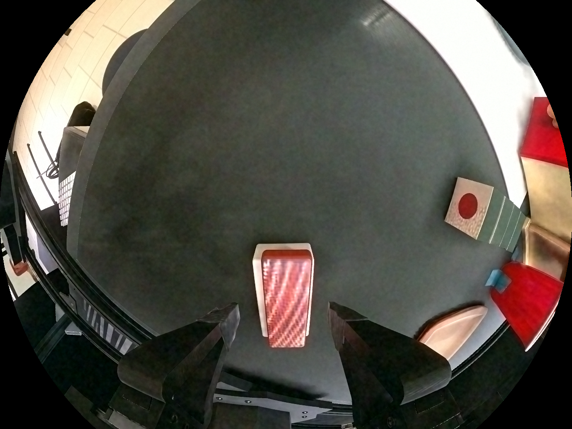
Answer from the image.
(1) How far in front of the end effector tip, along its axis, is the spot at pixel x=398, y=196? (in millimeters) Answer in a sentence.
Solution: Ignoring sideways offset, the spot at pixel x=398, y=196 is ahead of the fingertips along the approach axis by 22 mm.
(2) I'd like the distance from the camera to the light brown tray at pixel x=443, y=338. (in millimeters) Answer in a sentence.
Solution: The camera sees the light brown tray at a depth of 171 mm.
(3) Calculate the tool-frame translation, excluding approach, that aligns the gripper with the light brown tray. (in millimeters) Answer in a sentence.
Solution: In the plane normal to the approach direction, the tool must move to align with the light brown tray by 220 mm to the right and 127 mm down.
(4) How far apart are the jaw tips and the spot at pixel x=343, y=241? (in millimeters) Answer in a sentence.
Solution: Right now, the spot at pixel x=343, y=241 is 57 mm from the gripper tips.
(5) For the fingertips to meet the spot at pixel x=367, y=308, what sideways, vertical and forward/back shift is required? (in millimeters) Answer in a sentence.
Solution: From the current fingertip position, the spot at pixel x=367, y=308 is reached by moving 71 mm to the right, 33 mm down and 27 mm forward.
(6) Quick one: in the hand's frame, is the spot at pixel x=398, y=196 up or down from the tool line, and how far? (in millimeters) Answer in a sentence.
Solution: The TCP, moving up or down in the tool frame to center on the spot at pixel x=398, y=196, needs to go 64 mm up.
(7) How far do I shift left or right to line up with the spot at pixel x=398, y=196? (in millimeters) Answer in a sentence.
Solution: The sideways correction needed to align the end effector with the spot at pixel x=398, y=196 is 76 mm to the right.
